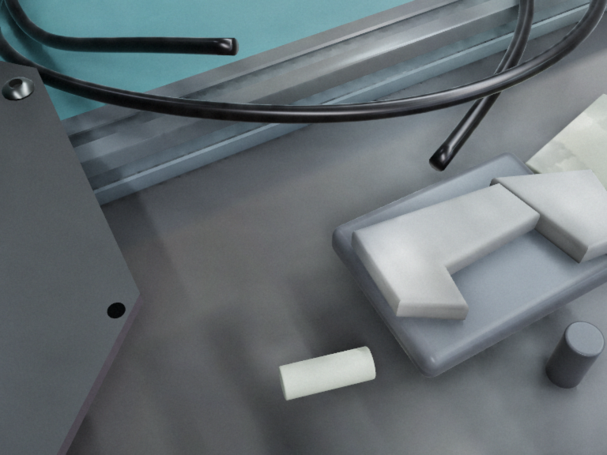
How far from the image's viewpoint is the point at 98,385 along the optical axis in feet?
0.422

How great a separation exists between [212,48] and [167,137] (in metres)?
0.029

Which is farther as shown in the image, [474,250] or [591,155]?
[591,155]

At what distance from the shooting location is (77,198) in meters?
0.154

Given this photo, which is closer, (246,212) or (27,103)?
(27,103)

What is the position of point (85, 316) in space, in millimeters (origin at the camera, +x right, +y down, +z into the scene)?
(-45, 19, 135)

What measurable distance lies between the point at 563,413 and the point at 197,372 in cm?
9.0

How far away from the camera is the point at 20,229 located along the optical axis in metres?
0.149

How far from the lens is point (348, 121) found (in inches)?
6.87

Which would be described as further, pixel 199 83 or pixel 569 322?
pixel 199 83

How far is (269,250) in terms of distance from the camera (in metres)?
0.186

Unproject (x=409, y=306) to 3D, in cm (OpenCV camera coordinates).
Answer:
(2.4, 1.8, 14.6)

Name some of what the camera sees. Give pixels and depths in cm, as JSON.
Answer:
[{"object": "coiled black cable", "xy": [502, 75], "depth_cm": 18.0}, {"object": "white angular block", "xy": [470, 272], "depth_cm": 15.8}]

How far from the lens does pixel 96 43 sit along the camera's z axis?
0.692 feet

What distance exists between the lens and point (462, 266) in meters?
0.157

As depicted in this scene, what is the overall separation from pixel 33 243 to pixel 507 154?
125 millimetres

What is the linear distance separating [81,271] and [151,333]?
0.035 meters

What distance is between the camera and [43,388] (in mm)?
126
